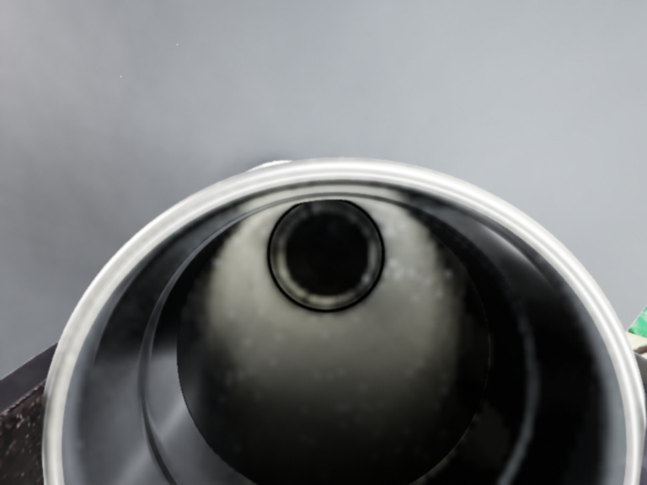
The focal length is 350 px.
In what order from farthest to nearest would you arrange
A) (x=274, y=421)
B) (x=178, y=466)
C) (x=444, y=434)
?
(x=274, y=421) → (x=444, y=434) → (x=178, y=466)

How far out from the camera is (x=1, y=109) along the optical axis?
308mm

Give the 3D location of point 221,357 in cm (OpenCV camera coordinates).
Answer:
(-3.6, 4.0, 12.2)

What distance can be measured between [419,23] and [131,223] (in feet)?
1.032

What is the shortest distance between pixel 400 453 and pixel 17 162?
0.384 m

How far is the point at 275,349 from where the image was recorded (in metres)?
0.179

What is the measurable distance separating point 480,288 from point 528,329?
0.015m

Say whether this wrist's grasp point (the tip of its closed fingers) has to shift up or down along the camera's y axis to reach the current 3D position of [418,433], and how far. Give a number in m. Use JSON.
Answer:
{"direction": "down", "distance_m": 0.032}

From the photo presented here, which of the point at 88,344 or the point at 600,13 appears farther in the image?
the point at 600,13

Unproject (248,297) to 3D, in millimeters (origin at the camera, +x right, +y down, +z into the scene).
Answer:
(-41, 30, 194)

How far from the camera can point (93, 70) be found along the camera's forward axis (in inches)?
12.11

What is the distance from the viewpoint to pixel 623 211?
33.2 cm

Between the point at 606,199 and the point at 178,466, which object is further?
the point at 606,199

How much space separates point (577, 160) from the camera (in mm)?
327

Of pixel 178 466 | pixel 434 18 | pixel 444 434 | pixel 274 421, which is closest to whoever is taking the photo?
pixel 178 466

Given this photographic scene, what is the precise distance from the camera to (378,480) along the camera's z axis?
9.4 centimetres

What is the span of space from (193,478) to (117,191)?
0.304m

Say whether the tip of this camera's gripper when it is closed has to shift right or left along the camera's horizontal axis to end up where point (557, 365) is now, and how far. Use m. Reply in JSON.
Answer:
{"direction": "right", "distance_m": 0.037}

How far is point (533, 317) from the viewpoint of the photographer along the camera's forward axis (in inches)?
2.46

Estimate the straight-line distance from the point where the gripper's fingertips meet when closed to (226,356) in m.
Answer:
0.066

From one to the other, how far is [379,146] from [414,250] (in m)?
0.181

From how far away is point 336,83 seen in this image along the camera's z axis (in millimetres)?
315

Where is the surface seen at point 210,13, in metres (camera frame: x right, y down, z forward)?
(-0.099, -0.200, 0.307)

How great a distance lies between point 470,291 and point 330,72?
278 mm

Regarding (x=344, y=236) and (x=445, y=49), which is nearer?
(x=344, y=236)

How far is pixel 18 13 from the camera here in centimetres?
30.2

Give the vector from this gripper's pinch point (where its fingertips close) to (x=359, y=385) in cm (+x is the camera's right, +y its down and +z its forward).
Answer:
(1.3, 3.9, 7.7)
